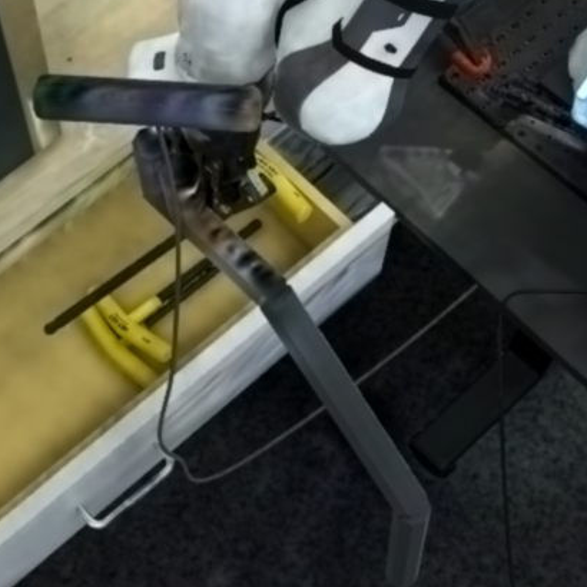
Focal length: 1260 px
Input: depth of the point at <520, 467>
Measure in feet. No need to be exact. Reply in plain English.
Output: The depth of the point at <520, 467> is 7 feet.
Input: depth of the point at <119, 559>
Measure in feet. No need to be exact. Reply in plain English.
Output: The depth of the point at <119, 559> is 6 feet.
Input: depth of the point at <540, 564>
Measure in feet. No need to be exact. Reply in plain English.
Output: The depth of the point at <540, 564> is 7 feet.
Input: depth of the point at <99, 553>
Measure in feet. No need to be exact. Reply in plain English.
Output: The depth of the point at <99, 553> is 6 feet.
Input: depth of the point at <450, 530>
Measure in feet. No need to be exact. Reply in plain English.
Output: The depth of the point at <450, 530> is 7 feet.
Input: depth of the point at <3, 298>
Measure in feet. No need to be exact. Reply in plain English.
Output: The depth of the point at <3, 298> is 5 feet.
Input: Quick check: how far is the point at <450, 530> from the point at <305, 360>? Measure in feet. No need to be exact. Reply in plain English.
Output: The distance separating the point at <450, 530> and the point at <305, 360> is roughly 4 feet.
